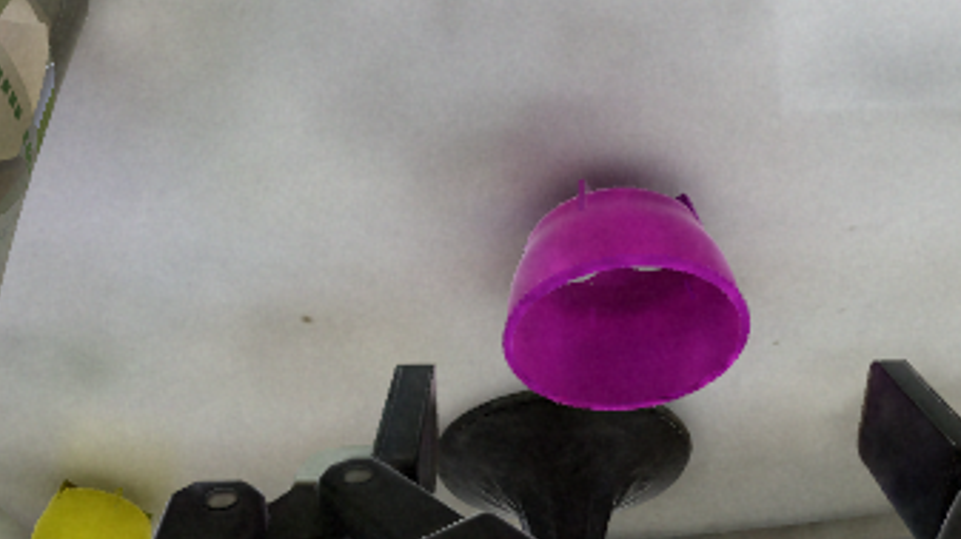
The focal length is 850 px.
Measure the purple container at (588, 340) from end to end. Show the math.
Physical span: about 5.6 cm
Opposite edges: (510, 283), (749, 317)
Span in the image = sqrt((749 - 510)^2 + (317 - 283)^2) = 241 px
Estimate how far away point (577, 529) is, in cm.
28.2
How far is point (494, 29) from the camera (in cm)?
17.2
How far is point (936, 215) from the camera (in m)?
0.211
